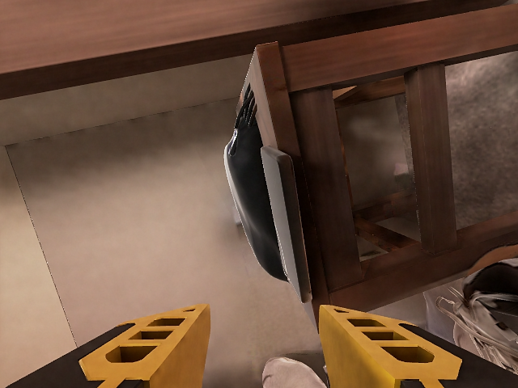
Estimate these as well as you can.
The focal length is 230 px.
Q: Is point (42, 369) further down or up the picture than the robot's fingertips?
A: down
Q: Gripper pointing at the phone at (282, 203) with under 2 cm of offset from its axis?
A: no
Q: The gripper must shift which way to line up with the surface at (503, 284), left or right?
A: right
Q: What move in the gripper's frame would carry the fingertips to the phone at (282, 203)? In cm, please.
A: right 2.0, then up 3.5, then forward 11.8
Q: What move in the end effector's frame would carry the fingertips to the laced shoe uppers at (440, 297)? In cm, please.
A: right 25.5, then down 11.6, then forward 20.0
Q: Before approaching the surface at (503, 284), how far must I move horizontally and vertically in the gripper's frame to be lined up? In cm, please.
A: right 26.5, then down 5.8
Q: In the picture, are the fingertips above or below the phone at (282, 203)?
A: below
